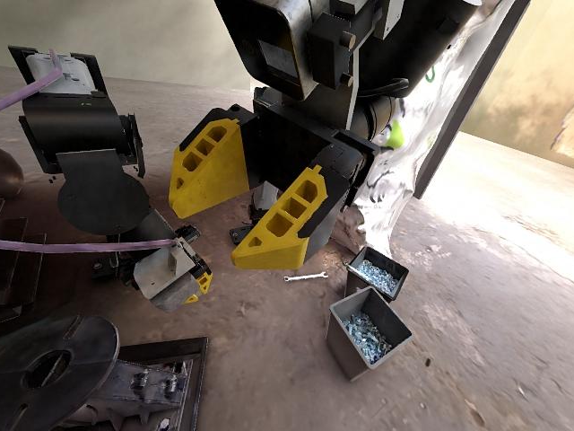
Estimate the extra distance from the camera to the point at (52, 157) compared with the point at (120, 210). 35 millimeters
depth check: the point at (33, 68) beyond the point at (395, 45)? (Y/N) Y
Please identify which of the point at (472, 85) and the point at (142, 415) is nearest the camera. the point at (142, 415)
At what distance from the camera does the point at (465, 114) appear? 861 millimeters
